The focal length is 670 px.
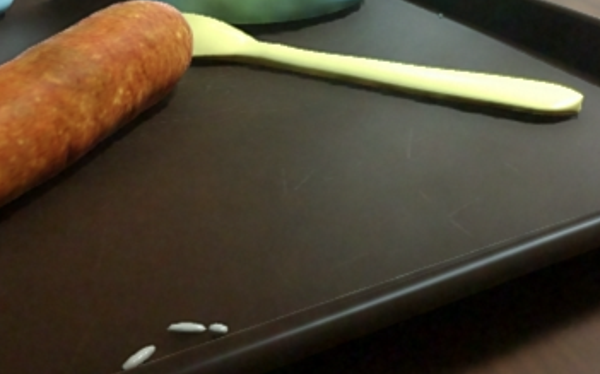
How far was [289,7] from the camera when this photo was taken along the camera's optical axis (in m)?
0.243

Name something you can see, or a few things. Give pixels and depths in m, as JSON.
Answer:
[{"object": "pale yellow spoon", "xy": [226, 43], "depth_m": 0.217}]

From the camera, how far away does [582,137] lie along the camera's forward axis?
161 mm

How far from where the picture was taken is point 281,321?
8.7 centimetres

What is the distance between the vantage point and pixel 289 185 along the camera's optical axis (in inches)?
5.82

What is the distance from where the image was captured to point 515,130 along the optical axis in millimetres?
166

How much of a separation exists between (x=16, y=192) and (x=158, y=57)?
0.051 metres

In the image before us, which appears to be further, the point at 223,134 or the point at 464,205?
the point at 223,134

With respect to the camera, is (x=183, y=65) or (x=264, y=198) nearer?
(x=264, y=198)

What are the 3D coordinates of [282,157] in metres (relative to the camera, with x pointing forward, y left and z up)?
(0.159, 0.004, 0.007)

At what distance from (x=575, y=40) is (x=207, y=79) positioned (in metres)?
0.116

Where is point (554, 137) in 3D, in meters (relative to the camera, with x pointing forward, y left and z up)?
(0.161, -0.064, 0.012)

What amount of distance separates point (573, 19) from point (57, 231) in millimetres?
162

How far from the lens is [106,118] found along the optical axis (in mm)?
157

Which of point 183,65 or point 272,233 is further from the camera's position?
point 183,65

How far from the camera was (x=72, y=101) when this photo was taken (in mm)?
147

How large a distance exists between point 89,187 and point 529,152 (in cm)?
10.0

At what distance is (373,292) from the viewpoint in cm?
9.0
